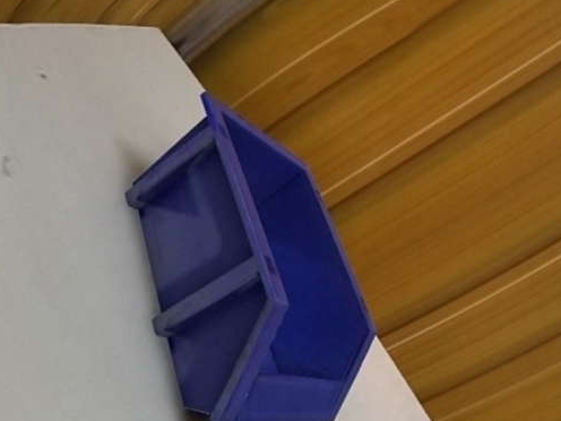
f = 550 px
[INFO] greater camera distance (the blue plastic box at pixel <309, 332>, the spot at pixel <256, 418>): The blue plastic box at pixel <309, 332>
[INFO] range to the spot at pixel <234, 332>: 26 cm
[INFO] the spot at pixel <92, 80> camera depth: 37 cm
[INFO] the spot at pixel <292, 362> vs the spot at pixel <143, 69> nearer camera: The spot at pixel <292, 362>
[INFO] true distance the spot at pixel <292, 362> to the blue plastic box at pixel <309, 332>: 2 cm
